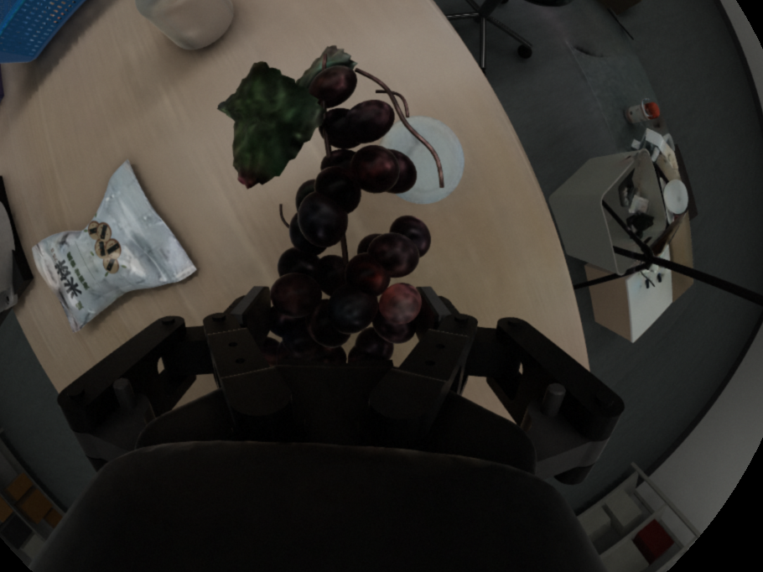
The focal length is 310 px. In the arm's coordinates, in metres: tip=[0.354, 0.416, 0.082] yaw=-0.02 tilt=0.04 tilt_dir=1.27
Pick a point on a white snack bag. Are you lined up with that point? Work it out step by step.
White snack bag: at (121, 225)
Going straight down, the gripper lands at: (343, 257)
Offset right in the picture ≈ -0.217 m
Offset up in the picture ≈ 0.033 m
Picture right, in the arm's axes = (cos(yaw), sin(yaw)) = (cos(-0.02), sin(-0.02)) = (1.000, -0.020)
Picture up, in the arm's axes = (-sin(yaw), cos(yaw)) = (0.020, 1.000)
Move = offset right × picture right + offset up × picture up = -0.217 × (1.000, -0.020) + 0.033 × (0.020, 1.000) = (-0.216, 0.037) m
Goal = tip + move = (0.354, 0.416) + (-0.216, 0.037) = (0.138, 0.453) m
Length of the move = √((-0.216)² + 0.037²) = 0.219 m
Lined up (within 0.02 m)? 0.219 ≥ 0.02, so no
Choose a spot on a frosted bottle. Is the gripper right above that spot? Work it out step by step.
Frosted bottle: at (192, 8)
Going straight down, the gripper lands at: (343, 257)
Offset right in the picture ≈ -0.121 m
Offset up in the picture ≈ 0.211 m
Picture right, in the arm's axes = (cos(yaw), sin(yaw)) = (cos(-0.02), sin(-0.02)) = (1.000, -0.020)
Picture up, in the arm's axes = (-sin(yaw), cos(yaw)) = (0.020, 1.000)
Move = offset right × picture right + offset up × picture up = -0.121 × (1.000, -0.020) + 0.211 × (0.020, 1.000) = (-0.117, 0.213) m
Goal = tip + move = (0.354, 0.416) + (-0.117, 0.213) = (0.237, 0.629) m
Length of the move = √((-0.117)² + 0.213²) = 0.243 m
Lined up (within 0.02 m)? 0.243 ≥ 0.02, so no
